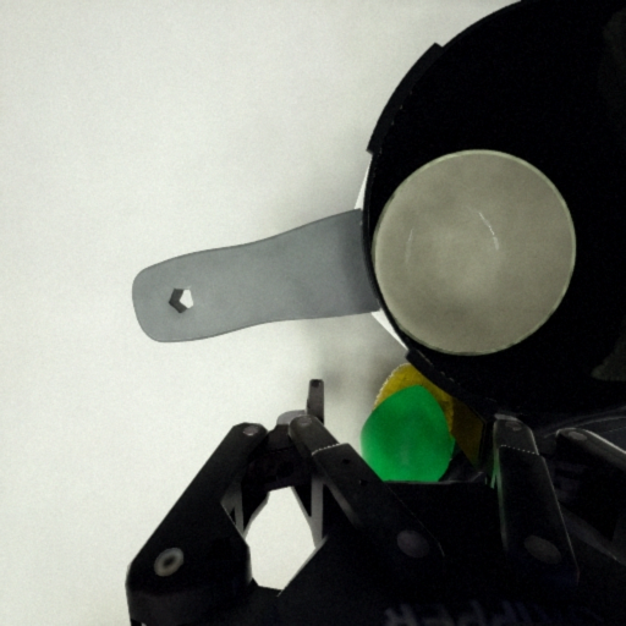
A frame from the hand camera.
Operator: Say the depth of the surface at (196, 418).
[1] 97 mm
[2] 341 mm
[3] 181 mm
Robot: [3]
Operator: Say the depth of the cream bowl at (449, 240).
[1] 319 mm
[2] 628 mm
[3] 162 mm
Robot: [3]
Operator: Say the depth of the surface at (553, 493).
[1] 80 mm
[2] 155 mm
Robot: [1]
